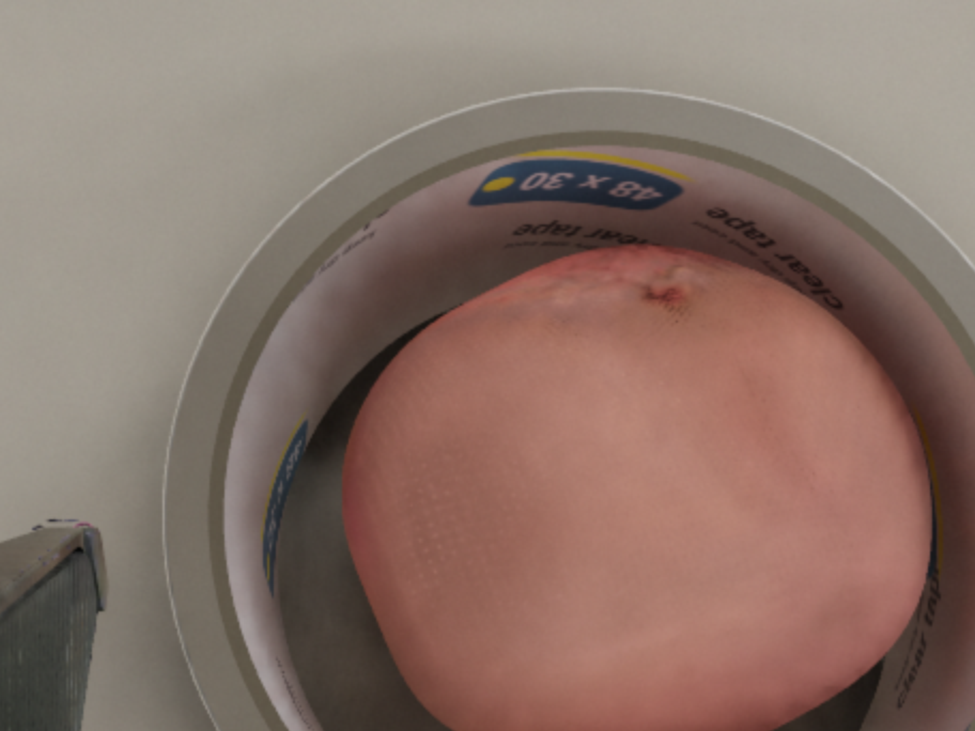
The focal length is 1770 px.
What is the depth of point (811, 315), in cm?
17.1
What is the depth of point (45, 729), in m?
0.093
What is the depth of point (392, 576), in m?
0.170
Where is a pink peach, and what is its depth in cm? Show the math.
Pixel: (663, 608)
Opposite edges: (382, 634), (891, 380)
Apparent size = √((891 − 382)² + (634 − 380)²) = 569 px
Real size ≈ 5.5 cm
Depth = focal length × real size / apparent size = 1770 × 5.5 / 569 = 17.1 cm
